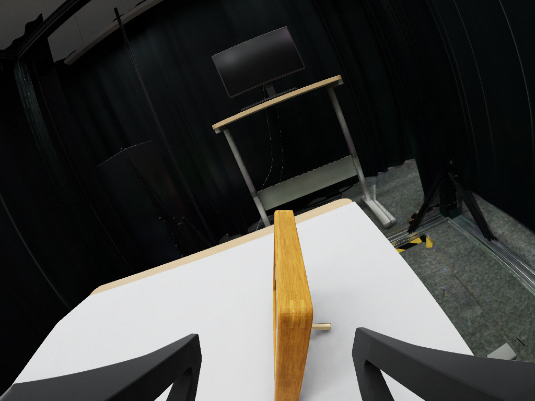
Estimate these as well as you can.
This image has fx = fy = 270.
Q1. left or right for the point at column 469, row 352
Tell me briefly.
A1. right

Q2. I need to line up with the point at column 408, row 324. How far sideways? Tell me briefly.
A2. Approximately 134 mm right.

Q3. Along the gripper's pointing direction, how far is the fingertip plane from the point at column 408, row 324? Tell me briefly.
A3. It's 113 mm.

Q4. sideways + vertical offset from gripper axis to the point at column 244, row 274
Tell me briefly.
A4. Shift 42 mm left and 107 mm down.

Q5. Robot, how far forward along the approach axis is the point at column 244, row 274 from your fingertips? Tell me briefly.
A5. Something like 328 mm.

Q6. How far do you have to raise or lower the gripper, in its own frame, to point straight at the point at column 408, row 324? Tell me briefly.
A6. It's 78 mm down.

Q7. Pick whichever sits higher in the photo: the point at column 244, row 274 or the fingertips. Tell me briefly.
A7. In the photo, the point at column 244, row 274 appears higher than the fingertips.

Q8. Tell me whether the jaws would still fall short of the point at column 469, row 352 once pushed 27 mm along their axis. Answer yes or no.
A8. yes

